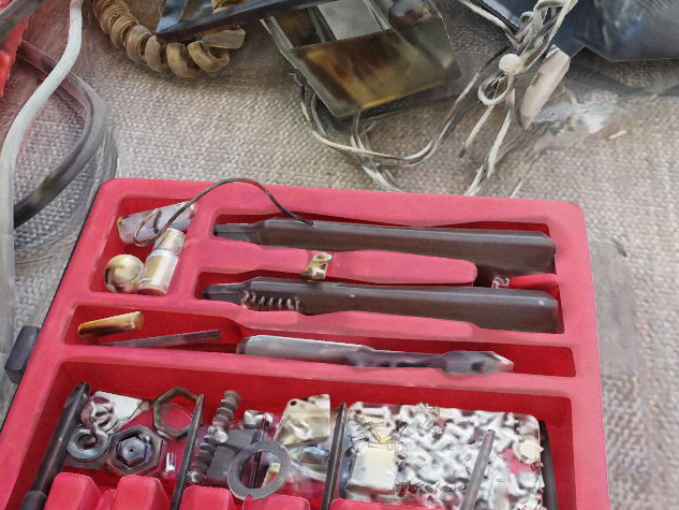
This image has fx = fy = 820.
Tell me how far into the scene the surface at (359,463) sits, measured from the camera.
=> 18.4 cm
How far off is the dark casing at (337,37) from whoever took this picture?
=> 27.8 cm
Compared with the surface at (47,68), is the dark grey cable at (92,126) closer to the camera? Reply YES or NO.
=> YES
